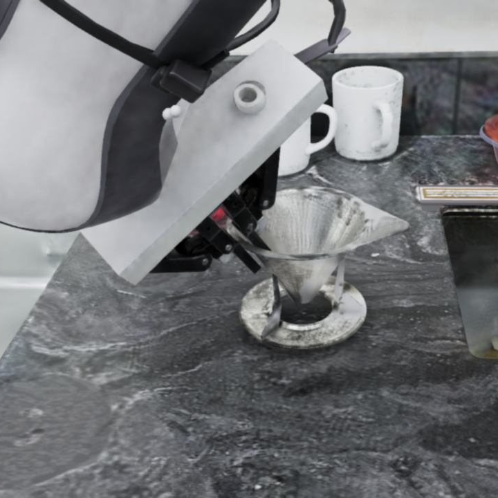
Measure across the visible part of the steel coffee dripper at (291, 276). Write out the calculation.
Physical size ≈ 13.1 cm
Endpoints: (260, 340), (335, 189)
Size in the image = √((335 - 260)² + (340 - 189)²) = 169 px
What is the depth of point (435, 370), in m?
0.537
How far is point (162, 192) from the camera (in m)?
0.344
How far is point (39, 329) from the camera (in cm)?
60.3
